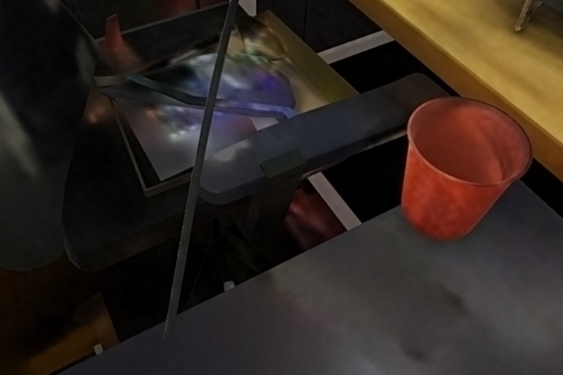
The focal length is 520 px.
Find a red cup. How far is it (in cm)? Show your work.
Pixel: (449, 153)
Edges: (403, 212), (500, 109)
Span in the image = sqrt((500 - 403)^2 + (212 - 109)^2) = 141 px
Physical span ≈ 10.1 cm
Depth = focal length * physical span / span in the image = 520 * 10.1 / 141 = 37.2 cm
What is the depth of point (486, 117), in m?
0.371
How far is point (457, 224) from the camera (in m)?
0.365
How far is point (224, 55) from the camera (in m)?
0.241
